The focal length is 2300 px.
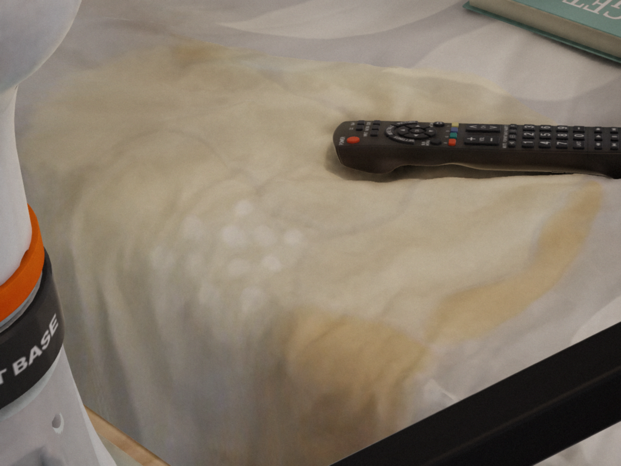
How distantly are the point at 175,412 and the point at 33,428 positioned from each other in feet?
1.362

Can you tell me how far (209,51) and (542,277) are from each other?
1.081 ft

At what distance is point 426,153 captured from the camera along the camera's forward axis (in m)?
1.435

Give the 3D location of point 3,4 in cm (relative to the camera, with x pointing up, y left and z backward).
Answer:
(8.3, 11.1, -83.2)

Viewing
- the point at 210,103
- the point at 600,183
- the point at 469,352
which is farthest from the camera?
the point at 210,103

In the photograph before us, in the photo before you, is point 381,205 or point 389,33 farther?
point 389,33

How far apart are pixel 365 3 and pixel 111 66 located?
0.200 metres

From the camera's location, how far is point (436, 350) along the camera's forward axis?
1.314m

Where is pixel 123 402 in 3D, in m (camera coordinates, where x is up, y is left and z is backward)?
(-0.107, 0.118, -1.453)

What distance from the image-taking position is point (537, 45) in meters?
1.559

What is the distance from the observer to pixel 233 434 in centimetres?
141.0

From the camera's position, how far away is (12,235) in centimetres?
98.9

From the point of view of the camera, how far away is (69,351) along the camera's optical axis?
1.479 meters

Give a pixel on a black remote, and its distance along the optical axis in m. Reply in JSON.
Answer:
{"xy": [500, 152], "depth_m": 1.428}

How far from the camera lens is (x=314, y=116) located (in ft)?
4.924

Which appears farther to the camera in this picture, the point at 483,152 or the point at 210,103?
the point at 210,103

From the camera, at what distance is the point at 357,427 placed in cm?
131.1

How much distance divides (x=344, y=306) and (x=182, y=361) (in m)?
0.119
